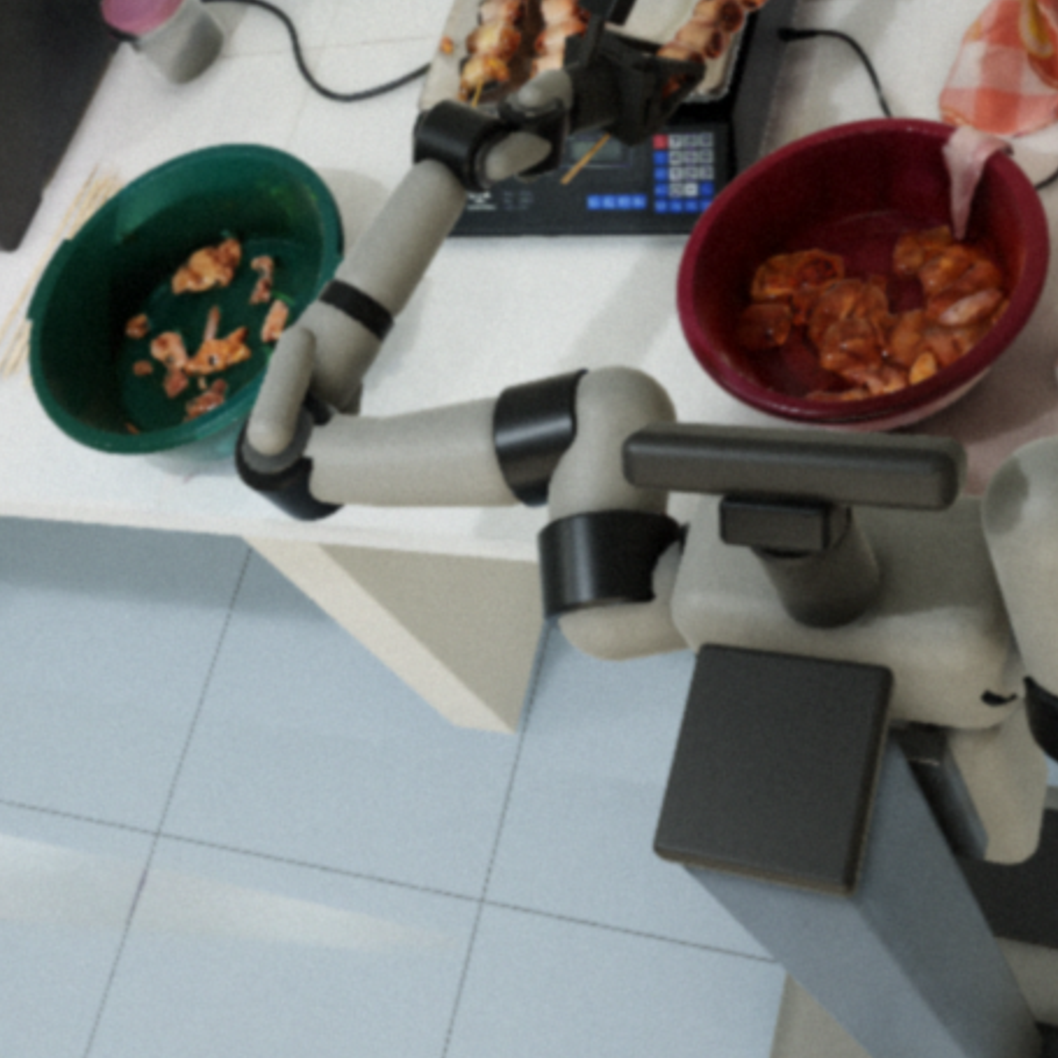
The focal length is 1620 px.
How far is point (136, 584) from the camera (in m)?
2.783
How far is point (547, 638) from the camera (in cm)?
238.4
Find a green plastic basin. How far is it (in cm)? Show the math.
Position in the image: (101, 412)
Edges: (90, 448), (262, 144)
Size in pixels = sqrt((262 - 90)**2 + (448 - 144)**2) = 349 px
Physical size ~ 36.2 cm
Distance from the camera = focal length * physical size / size in pixels = 1620 * 36.2 / 349 = 168.0 cm
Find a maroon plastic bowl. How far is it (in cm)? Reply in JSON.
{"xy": [849, 208], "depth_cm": 141.6}
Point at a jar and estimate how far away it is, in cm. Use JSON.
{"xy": [182, 43], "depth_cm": 188.8}
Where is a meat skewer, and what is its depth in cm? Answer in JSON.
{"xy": [691, 43], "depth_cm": 140.3}
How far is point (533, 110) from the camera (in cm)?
128.5
